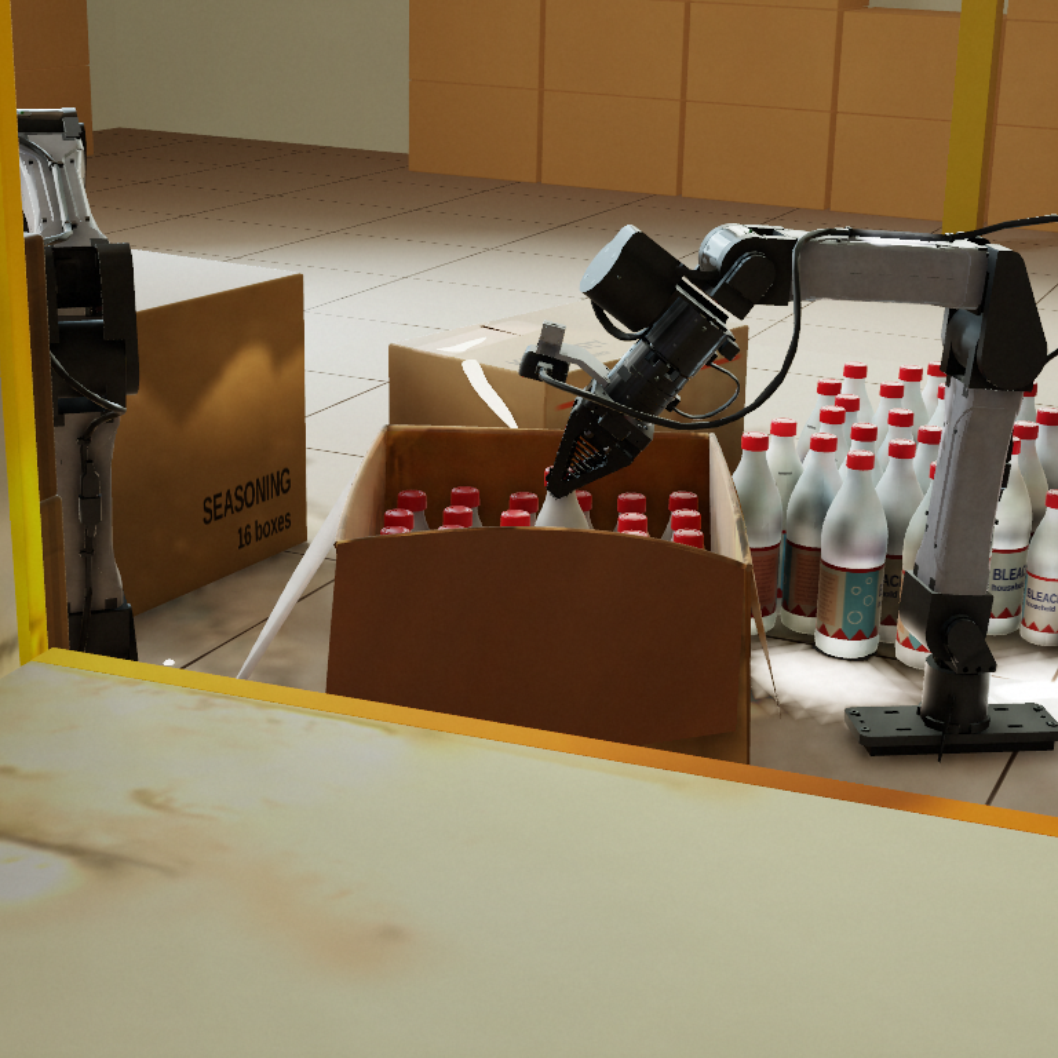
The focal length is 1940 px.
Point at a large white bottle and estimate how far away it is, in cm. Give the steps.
Position in the image: (845, 588)
Endpoints: (843, 656), (860, 471)
Span in the image = sqrt((860 - 843)^2 + (656 - 471)^2) = 186 px
Actual span: about 19.8 cm
Distance = focal length * actual span / span in the image = 1940 * 19.8 / 186 = 206.5 cm
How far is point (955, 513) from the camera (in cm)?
176.2
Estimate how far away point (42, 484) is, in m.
1.292
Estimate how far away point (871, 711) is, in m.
1.868
